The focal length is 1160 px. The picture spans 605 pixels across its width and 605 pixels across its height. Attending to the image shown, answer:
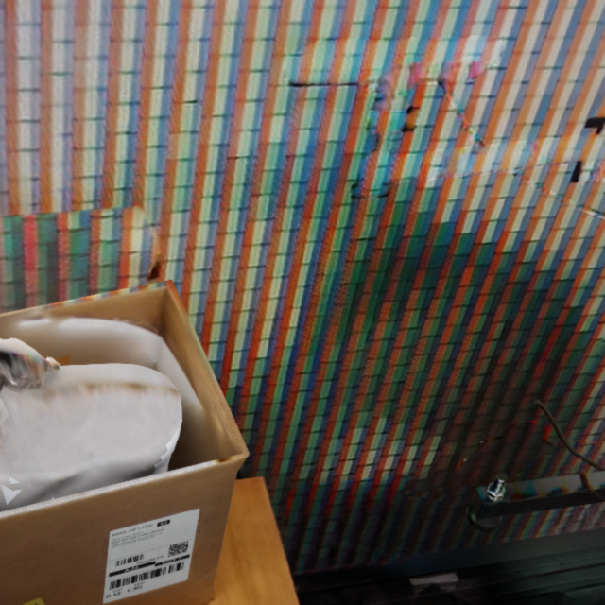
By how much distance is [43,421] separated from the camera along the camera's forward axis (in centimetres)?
118.2

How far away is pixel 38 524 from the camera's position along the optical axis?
45.72 inches

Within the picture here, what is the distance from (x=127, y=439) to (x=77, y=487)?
7.3 centimetres

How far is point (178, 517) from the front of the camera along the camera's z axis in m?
1.256

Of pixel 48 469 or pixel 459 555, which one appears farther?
pixel 459 555

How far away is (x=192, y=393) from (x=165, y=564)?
0.649 ft

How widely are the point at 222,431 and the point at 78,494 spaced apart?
0.185 metres

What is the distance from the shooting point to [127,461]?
1.223 m

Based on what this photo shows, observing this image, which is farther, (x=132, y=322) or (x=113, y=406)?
(x=132, y=322)

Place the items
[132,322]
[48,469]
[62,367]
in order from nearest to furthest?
[48,469] → [62,367] → [132,322]

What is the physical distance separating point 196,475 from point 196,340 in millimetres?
177

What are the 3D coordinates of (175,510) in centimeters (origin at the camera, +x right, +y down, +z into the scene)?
(-13.7, 22.4, 124.6)

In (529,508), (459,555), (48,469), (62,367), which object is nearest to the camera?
(529,508)

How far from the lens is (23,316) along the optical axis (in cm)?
131.6

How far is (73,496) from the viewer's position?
115.3 cm

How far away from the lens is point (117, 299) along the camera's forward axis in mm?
1364

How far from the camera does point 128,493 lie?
1.185 m

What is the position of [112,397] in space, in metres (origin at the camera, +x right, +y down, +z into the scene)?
(-0.203, 0.101, 1.236)

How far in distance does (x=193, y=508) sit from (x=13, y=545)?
7.66 inches

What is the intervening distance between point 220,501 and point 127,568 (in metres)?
0.135

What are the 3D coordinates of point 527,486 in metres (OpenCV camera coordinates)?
(0.208, 0.170, 1.072)

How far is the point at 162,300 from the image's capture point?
139.8 centimetres

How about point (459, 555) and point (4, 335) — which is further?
point (459, 555)
